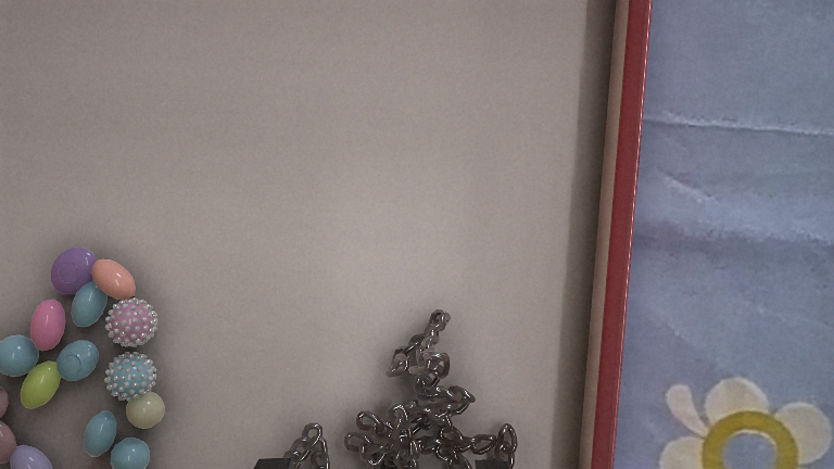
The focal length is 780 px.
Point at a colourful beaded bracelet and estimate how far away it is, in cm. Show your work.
Pixel: (118, 284)
Endpoints: (68, 249), (135, 347)
Span in the image = √((135 - 68)² + (347 - 249)²) = 119 px
Physical span ≈ 3.1 cm
Depth = focal length × physical span / span in the image = 780 × 3.1 / 119 = 20.3 cm
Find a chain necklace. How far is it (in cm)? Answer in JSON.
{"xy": [400, 431], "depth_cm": 20.2}
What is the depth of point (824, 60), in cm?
20.5
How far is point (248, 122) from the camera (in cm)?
20.7
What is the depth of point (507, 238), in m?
0.208
